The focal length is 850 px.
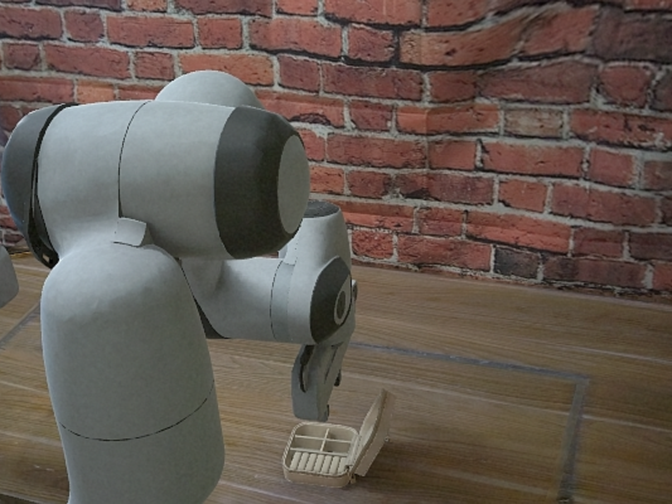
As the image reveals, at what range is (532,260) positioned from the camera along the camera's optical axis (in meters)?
1.603

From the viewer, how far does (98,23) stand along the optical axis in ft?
5.355

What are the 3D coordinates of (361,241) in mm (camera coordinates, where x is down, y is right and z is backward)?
(-22, 51, -1717)

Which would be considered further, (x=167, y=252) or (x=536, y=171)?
(x=536, y=171)

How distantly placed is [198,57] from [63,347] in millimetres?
1187

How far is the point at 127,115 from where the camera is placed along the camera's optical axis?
1.835 ft

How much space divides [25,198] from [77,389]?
137mm

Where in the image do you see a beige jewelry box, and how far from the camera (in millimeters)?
(336, 447), 1266 millimeters

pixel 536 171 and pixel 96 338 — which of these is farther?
pixel 536 171

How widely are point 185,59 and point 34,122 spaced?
1.090 metres

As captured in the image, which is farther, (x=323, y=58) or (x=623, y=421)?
(x=323, y=58)

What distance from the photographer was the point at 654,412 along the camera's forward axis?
1309 millimetres

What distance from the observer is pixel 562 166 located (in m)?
1.522

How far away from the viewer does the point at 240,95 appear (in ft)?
2.141

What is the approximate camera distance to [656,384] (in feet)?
4.473

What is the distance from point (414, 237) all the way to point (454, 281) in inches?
4.62

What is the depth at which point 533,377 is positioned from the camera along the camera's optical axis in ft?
4.583

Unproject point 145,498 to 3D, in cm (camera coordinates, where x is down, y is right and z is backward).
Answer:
(16.4, -12.6, -55.8)
